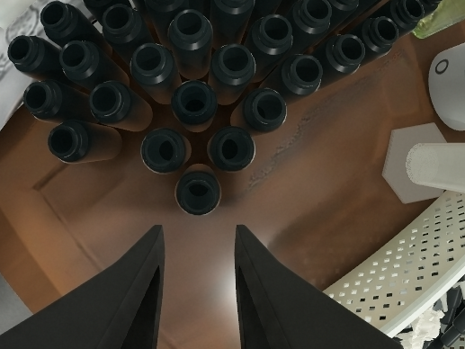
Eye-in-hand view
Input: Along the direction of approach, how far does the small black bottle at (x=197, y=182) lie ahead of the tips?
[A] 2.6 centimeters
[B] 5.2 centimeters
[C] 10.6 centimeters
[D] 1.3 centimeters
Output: [D] 1.3 centimeters
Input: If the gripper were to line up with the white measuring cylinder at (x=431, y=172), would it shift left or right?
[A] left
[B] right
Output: [B] right
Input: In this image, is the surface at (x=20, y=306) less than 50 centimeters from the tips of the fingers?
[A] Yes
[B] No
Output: [A] Yes
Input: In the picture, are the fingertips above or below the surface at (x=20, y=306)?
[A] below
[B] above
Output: [B] above
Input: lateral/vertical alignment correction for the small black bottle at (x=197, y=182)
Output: 0.1 centimeters left / 1.6 centimeters up
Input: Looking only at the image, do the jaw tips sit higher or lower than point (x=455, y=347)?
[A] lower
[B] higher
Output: [B] higher
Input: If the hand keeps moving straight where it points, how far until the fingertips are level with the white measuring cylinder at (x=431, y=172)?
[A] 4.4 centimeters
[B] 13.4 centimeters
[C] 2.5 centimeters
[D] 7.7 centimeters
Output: [A] 4.4 centimeters
